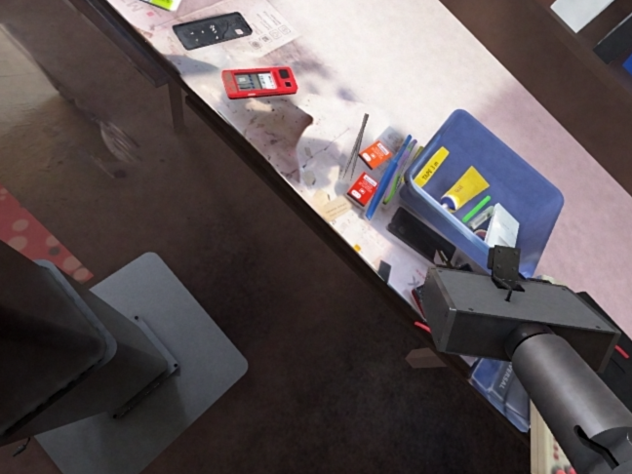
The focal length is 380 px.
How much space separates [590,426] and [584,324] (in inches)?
4.94

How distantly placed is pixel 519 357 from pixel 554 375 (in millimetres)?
35

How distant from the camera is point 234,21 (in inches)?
24.91

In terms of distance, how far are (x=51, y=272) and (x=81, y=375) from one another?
135 mm

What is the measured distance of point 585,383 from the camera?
9.27 inches

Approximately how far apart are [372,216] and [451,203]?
0.438ft

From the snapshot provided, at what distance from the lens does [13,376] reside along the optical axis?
327 mm

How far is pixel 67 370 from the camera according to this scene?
1.396ft

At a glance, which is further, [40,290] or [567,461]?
[567,461]

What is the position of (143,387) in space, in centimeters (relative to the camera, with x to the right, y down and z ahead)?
(-45.8, 40.5, 108.8)

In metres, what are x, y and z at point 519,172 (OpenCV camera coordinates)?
(0.366, -0.117, 0.632)

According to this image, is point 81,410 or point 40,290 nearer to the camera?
point 40,290

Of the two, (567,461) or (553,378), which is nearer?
(553,378)

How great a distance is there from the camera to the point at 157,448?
1.068 m

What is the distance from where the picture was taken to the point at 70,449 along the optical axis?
1.026m

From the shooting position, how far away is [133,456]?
105.0cm

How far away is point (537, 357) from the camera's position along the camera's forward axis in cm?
26.9

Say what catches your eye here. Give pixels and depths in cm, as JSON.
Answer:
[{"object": "black phone back cover", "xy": [225, 22], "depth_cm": 62.7}]
